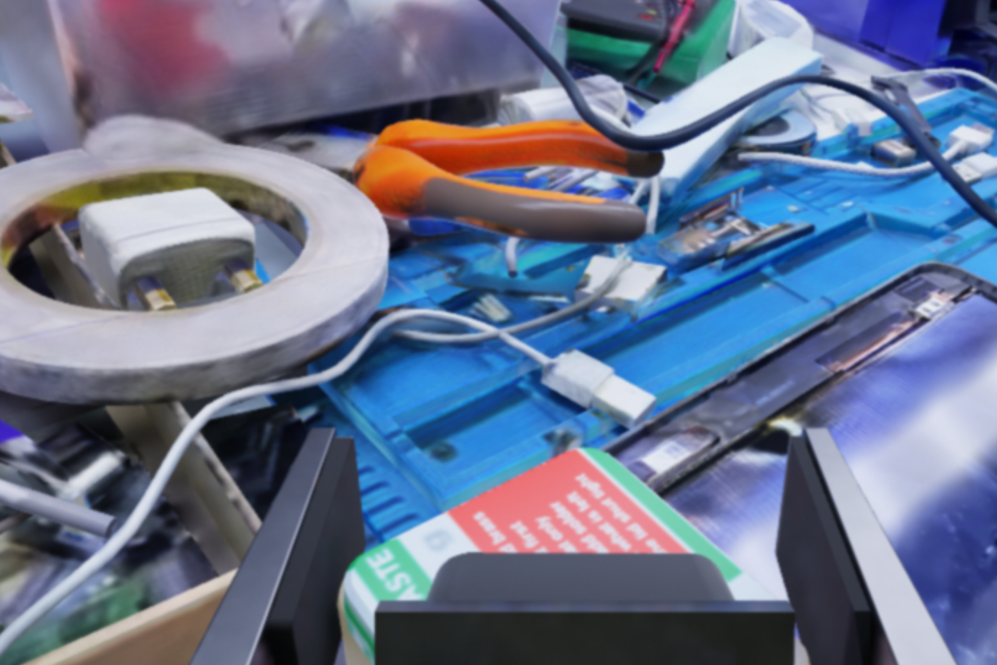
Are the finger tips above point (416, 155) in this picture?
No.
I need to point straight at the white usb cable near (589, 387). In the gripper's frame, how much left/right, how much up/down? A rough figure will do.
To line the gripper up with the white usb cable near (589, 387) in its own frame, it should move 1 cm right and 4 cm down.
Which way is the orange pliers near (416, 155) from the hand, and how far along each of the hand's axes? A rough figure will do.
Measured from the fingertips in the gripper frame, the orange pliers lie 5 cm left, 0 cm up and 16 cm forward.
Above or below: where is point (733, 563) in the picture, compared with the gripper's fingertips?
In the picture, point (733, 563) is below the gripper's fingertips.
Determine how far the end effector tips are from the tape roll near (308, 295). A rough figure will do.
The distance separating the tape roll near (308, 295) from the fingertips is 11 cm.
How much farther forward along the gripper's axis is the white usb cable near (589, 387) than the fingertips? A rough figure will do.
The along-axis distance from the fingertips to the white usb cable near (589, 387) works out to 10 cm.
